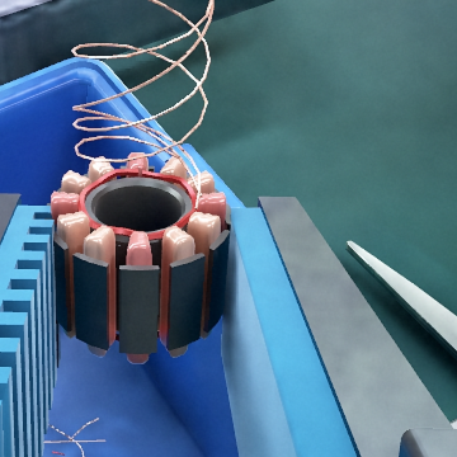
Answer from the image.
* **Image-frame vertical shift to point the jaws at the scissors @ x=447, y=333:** down
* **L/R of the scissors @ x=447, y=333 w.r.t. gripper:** right
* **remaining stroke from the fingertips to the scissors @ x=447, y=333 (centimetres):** 12
